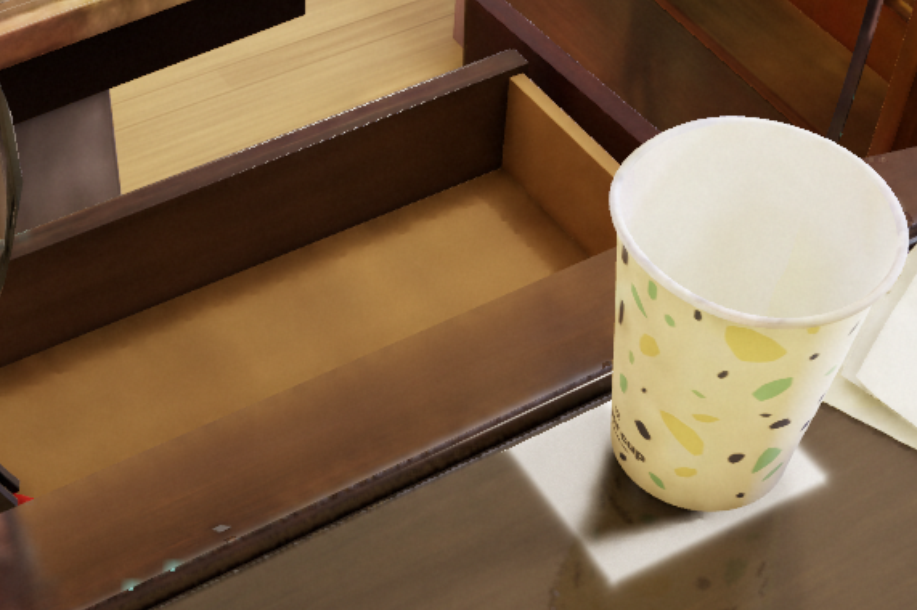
Q: Would you mind estimating how wide the white patterned paper cup is? Give it in centimetres.
A: 8 cm
Q: What's the overall length of the white patterned paper cup? Give it in centimetres.
A: 13 cm
